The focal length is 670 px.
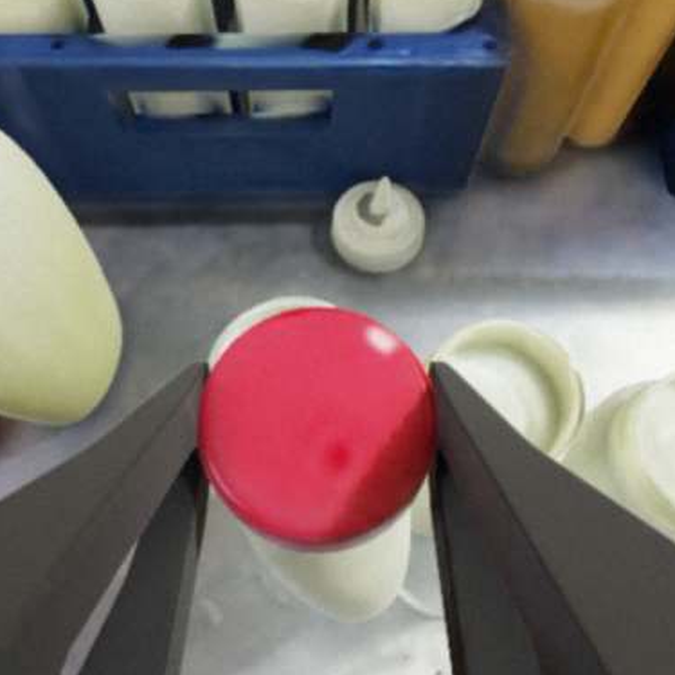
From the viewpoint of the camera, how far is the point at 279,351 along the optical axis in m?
0.11

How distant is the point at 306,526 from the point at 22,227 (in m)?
0.20

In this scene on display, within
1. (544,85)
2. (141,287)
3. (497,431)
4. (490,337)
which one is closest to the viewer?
(497,431)

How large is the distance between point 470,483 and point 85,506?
0.04m

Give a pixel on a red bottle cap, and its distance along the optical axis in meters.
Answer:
[330,472], 0.100 meters

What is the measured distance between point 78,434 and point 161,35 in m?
0.21

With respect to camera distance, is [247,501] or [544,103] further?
[544,103]

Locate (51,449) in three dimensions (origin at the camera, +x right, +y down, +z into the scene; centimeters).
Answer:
(-14.9, 5.7, 35.4)

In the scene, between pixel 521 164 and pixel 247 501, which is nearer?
pixel 247 501

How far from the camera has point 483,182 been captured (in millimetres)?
421

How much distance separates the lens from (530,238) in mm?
407

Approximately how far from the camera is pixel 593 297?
0.39m

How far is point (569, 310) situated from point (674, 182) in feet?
0.37

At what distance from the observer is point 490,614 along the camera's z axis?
0.312ft

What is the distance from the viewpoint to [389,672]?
1.044ft

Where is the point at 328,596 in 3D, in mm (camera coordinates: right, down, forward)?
(-2, 71, 187)

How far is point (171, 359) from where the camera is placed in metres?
0.37

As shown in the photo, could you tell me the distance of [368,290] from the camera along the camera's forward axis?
39.1 cm
